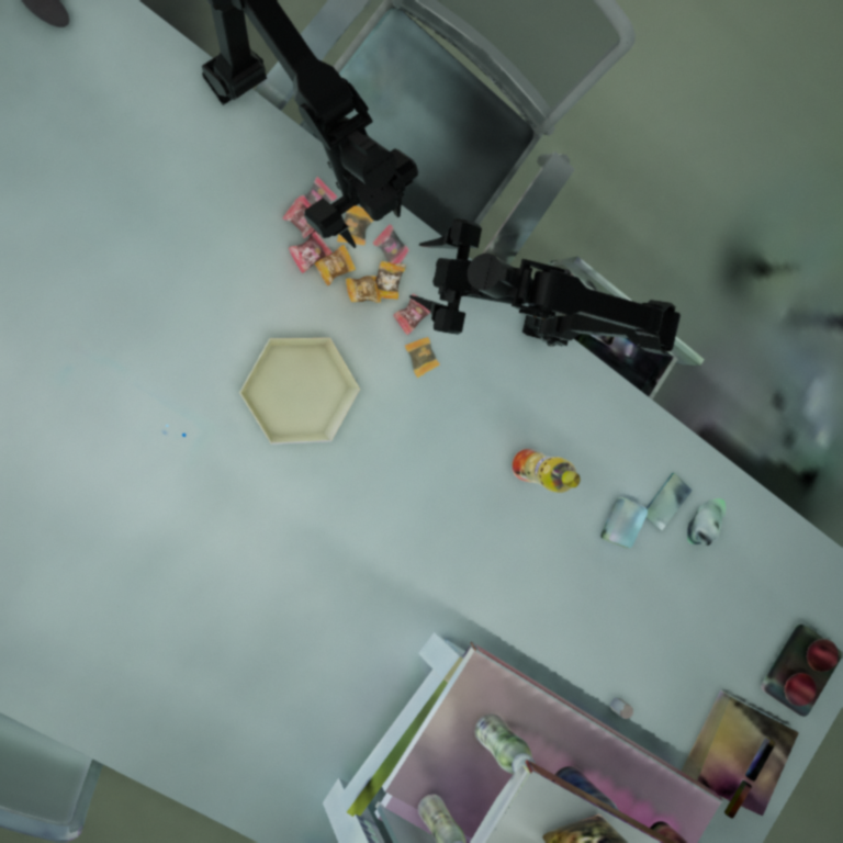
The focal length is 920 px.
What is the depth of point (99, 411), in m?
1.685
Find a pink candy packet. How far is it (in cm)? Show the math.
Location: (307, 253)
Edge pixels: (294, 261), (323, 241)
Size in the image = sqrt((323 - 294)^2 + (261 - 241)^2) = 35 px
Actual size ≈ 7.0 cm
Distance = focal length * actual size / size in the image = 920 * 7.0 / 35 = 184.0 cm
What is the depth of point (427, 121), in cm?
211.0
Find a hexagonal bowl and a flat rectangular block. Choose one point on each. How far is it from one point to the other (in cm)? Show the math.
Hexagonal bowl: pixel (292, 409), depth ≈ 178.6 cm
Flat rectangular block: pixel (655, 508), depth ≈ 204.4 cm
Offset in the image plane ≈ 79.7 cm
Depth offset = 204.4 - 178.6 = 25.8 cm
Straight-line distance = sqrt(offset in the image plane^2 + depth offset^2) = sqrt(79.7^2 + 25.8^2) = 83.8 cm
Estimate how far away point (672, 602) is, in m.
2.088
